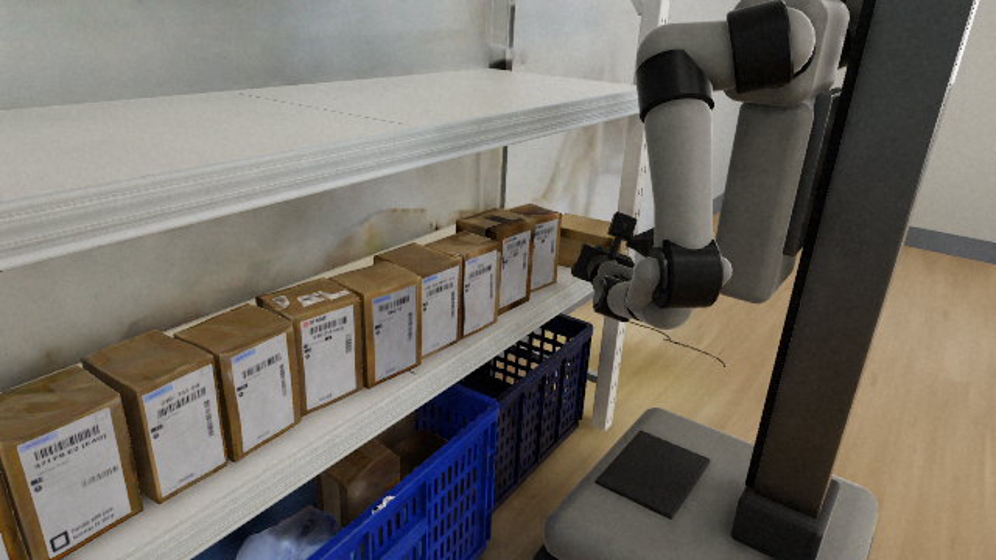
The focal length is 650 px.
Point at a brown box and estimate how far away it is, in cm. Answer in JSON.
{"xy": [248, 372], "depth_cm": 73.8}
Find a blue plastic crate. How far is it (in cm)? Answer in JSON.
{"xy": [487, 409], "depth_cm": 116.5}
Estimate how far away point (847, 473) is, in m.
1.57
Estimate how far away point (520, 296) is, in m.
1.18
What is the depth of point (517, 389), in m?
1.31
